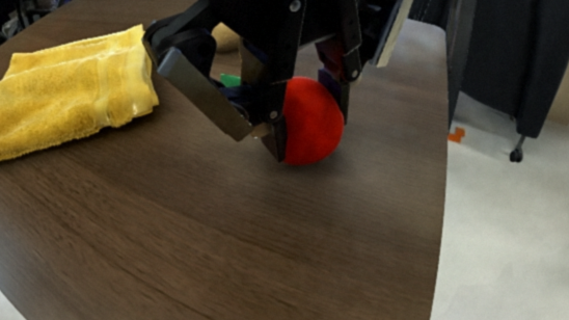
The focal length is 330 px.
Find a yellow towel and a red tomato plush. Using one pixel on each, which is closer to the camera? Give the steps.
Yellow towel: at (55, 97), depth ~ 23.7 cm
Red tomato plush: at (320, 138), depth ~ 18.5 cm
Depths: 18.5 < 23.7
Answer: red tomato plush
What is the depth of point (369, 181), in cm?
20.0
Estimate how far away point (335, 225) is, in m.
0.18
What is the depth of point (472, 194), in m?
1.06
